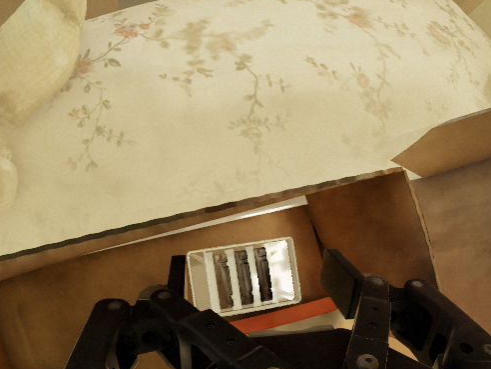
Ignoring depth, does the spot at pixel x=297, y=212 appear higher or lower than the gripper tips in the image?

higher

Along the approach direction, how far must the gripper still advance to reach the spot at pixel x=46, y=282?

3.2 cm

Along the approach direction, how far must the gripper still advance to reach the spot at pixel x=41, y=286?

3.0 cm

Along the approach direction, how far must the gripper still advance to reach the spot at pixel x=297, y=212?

5.7 cm

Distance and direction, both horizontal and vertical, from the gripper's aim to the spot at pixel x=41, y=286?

left 14.3 cm; down 3.2 cm

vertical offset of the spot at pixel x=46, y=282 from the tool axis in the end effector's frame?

down 2.9 cm

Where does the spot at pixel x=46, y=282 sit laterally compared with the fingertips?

left 13.9 cm

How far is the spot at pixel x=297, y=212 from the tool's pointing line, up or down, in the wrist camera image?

up 1.2 cm

